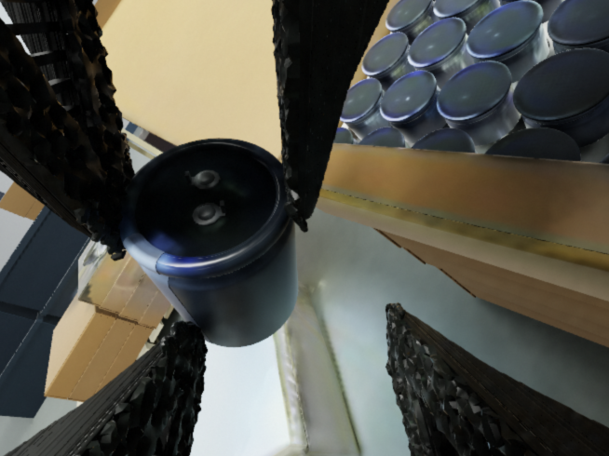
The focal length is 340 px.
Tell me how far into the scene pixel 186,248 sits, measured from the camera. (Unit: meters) 0.067 metres
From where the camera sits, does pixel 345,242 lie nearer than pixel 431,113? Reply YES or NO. NO
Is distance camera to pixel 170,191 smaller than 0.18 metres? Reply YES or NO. YES
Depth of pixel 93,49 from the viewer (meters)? 0.066 metres
